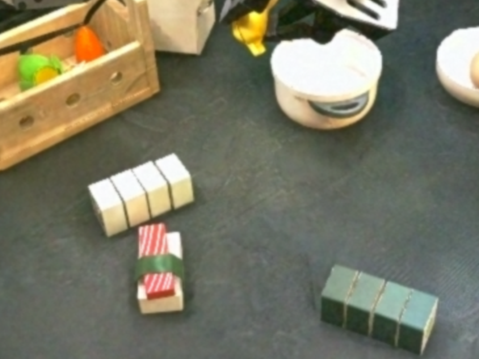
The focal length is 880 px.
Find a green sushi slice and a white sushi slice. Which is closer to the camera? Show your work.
Green sushi slice: pixel (365, 284), depth ≈ 72.2 cm
White sushi slice: pixel (155, 182), depth ≈ 81.7 cm
Comparison: 72.2 < 81.7
Answer: green sushi slice
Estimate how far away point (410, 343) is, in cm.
70.6
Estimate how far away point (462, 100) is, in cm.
91.8
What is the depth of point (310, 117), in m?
0.896
